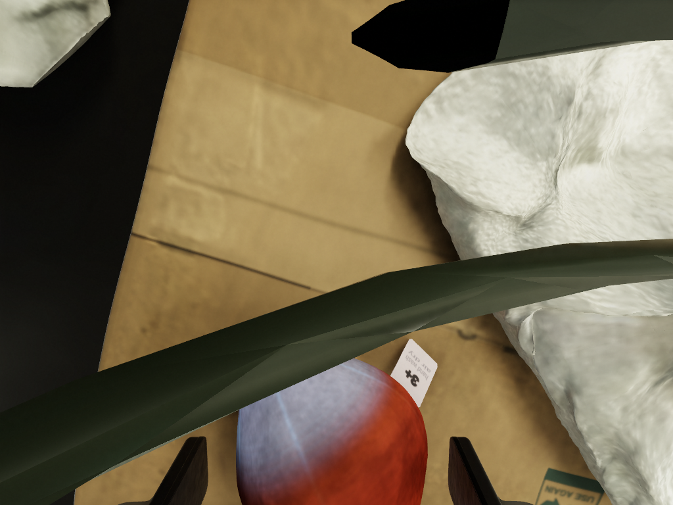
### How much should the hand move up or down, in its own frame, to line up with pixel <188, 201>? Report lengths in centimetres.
It's 9.1 centimetres up.

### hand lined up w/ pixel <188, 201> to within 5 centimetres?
No

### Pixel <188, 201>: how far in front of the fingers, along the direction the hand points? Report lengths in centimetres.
Around 2.5 centimetres forward.

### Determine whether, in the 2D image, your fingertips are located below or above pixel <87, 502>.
In the 2D image, the fingertips are above pixel <87, 502>.

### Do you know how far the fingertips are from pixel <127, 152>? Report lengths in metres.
Roughly 0.377 metres.

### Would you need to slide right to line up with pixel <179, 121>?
No

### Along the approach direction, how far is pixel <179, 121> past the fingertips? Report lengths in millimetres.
24 millimetres.

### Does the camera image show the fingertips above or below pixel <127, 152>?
The fingertips appear below pixel <127, 152> in the camera image.

